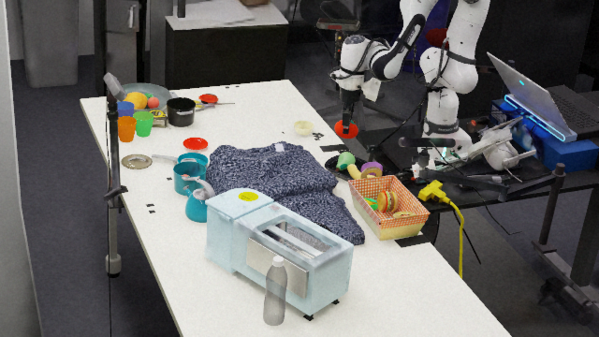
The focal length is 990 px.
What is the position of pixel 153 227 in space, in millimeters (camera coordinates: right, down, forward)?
(-480, 192, 3236)

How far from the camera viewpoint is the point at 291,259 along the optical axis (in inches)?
110.58

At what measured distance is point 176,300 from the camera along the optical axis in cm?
290.6

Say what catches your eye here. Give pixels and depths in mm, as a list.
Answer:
- green cup (144, 130): 3747 mm
- light blue toaster (236, 221): 2925 mm
- white vr headset (498, 156): 3621 mm
- grey pot lid (132, 163): 3570 mm
- laptop (548, 104): 3662 mm
- basket (411, 209): 3347 mm

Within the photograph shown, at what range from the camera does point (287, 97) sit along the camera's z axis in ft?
13.709

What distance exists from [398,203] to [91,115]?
51.43 inches

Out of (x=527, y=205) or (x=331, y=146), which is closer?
(x=331, y=146)

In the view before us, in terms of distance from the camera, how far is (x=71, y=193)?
4.859 meters

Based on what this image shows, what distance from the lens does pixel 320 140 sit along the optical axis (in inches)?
151.90

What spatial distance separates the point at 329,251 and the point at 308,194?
612mm

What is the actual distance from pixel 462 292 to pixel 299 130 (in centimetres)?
108.8

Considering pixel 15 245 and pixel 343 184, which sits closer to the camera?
pixel 15 245

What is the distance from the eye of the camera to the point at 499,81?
5304 millimetres

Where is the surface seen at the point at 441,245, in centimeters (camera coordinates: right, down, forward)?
(67.5, 36.8, 470.3)

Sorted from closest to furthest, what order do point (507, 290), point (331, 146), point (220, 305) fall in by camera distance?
point (220, 305) < point (331, 146) < point (507, 290)

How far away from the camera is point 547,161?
12.256 ft

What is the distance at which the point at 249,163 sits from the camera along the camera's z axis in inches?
135.78

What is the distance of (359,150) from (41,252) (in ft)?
6.226
